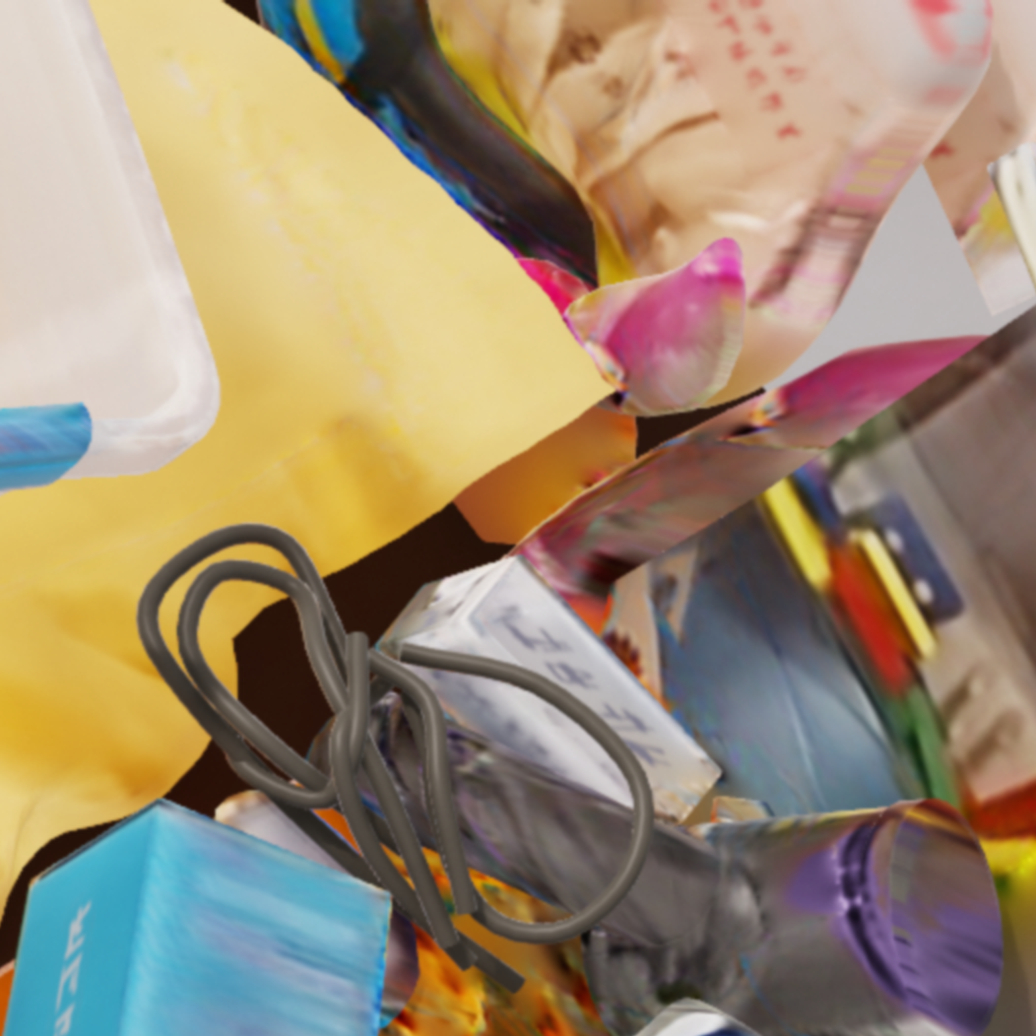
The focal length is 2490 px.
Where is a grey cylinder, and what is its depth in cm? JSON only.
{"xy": [657, 921], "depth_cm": 78.2}
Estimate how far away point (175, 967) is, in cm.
61.7
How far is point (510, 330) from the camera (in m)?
0.882
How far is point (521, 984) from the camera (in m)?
0.758
